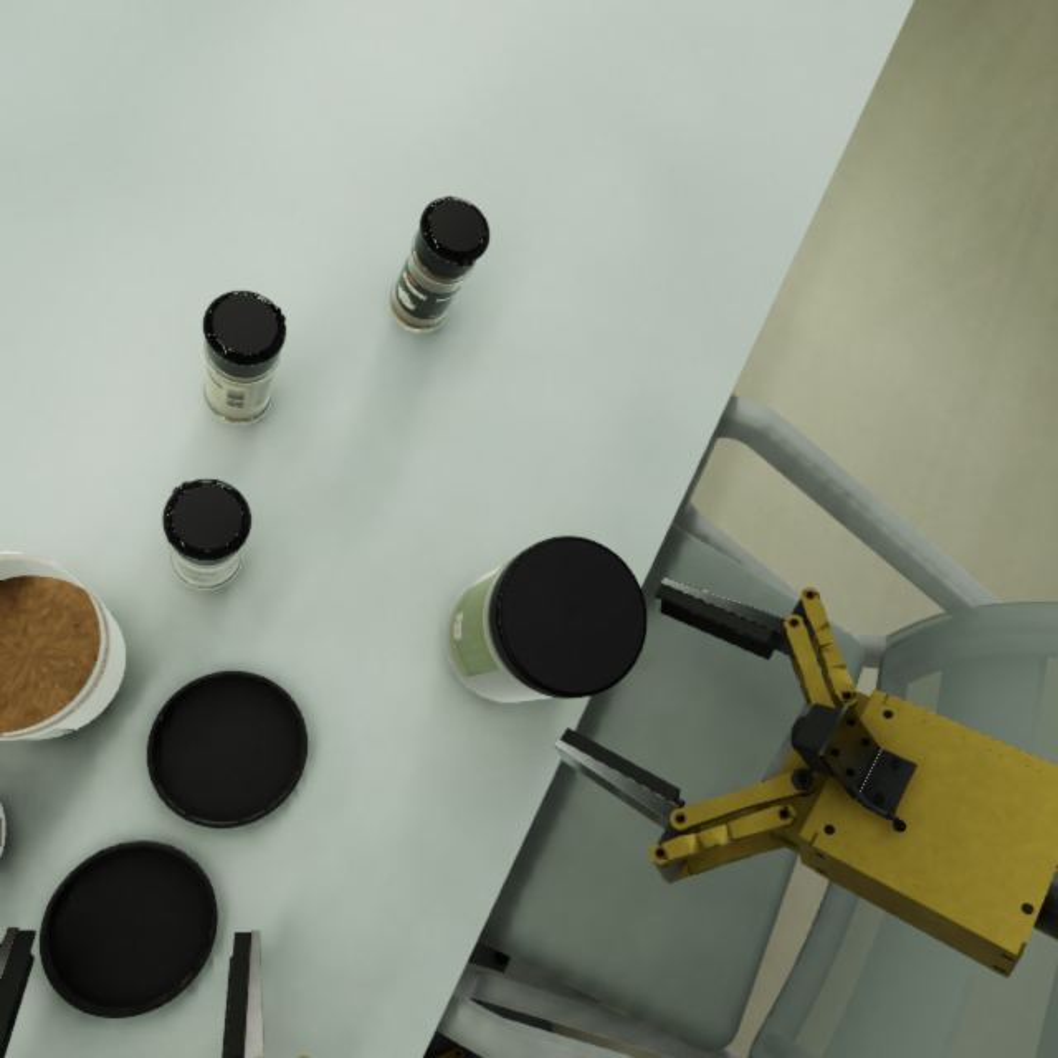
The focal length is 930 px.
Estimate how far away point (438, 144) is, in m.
0.66
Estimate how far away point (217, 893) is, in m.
0.51
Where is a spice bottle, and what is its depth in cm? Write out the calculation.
Position in the image: (238, 394)
Edges: (205, 381), (270, 389)
Span in the image = √((270 - 205)² + (389 - 381)²) = 65 px
Actual span ≈ 3.6 cm
Distance from the camera = focal length · actual span / span in the image = 930 · 3.6 / 65 = 51.5 cm
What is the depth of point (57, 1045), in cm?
47.5
